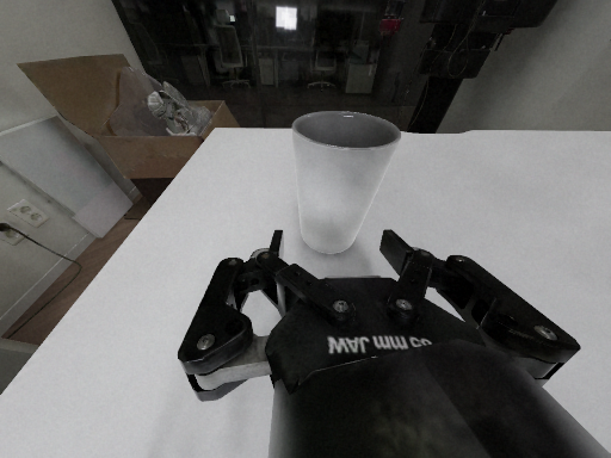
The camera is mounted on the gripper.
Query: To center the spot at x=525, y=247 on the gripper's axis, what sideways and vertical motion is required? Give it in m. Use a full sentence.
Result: In gripper coordinates, pointing the fingers straight at the spot at x=525, y=247 calls for a shift of 0.255m right and 0.043m down.
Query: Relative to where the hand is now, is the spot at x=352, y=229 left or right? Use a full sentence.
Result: With the gripper as reference, the spot at x=352, y=229 sits to the right.
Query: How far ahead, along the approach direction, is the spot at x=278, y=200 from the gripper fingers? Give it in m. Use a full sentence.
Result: Measured along the approach axis, the fingertips are short of the spot at x=278, y=200 by 0.121m.
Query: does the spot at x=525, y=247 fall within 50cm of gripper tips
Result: yes
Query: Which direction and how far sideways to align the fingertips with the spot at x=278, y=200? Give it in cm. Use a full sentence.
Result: Compared with the fingertips, the spot at x=278, y=200 sits off to the side by 6.1cm left.
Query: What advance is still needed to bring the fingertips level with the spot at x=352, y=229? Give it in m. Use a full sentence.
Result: The gripper's remaining advance to be level with the spot at x=352, y=229 is 0.011m.
